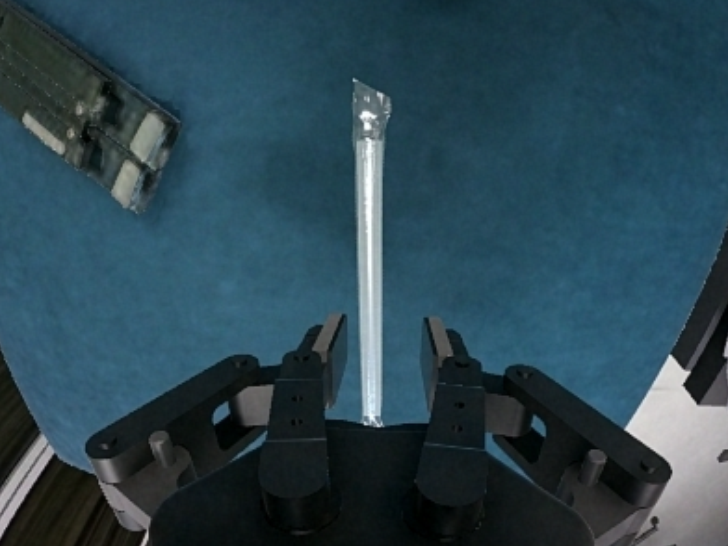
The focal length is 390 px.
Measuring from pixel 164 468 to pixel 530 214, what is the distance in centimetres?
20.0

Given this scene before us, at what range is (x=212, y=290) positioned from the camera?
0.760 feet

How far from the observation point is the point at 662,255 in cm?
20.1

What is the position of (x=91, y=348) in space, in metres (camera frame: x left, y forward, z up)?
(0.220, 0.262, -0.057)

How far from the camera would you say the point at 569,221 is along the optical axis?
19.9cm

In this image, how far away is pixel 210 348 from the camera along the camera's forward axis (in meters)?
0.251

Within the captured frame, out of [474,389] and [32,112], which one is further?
[32,112]

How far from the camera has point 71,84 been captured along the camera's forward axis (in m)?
0.161

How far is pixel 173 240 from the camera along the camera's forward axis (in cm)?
21.9

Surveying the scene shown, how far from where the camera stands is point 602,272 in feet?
0.689

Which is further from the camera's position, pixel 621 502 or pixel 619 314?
pixel 619 314

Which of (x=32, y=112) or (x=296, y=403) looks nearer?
(x=296, y=403)

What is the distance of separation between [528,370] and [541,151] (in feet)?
0.426

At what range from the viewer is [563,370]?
24.2 cm

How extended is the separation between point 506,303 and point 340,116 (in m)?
0.141

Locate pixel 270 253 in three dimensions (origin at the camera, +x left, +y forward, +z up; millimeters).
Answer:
(53, 219, 11)

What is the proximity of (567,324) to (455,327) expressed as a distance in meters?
0.074
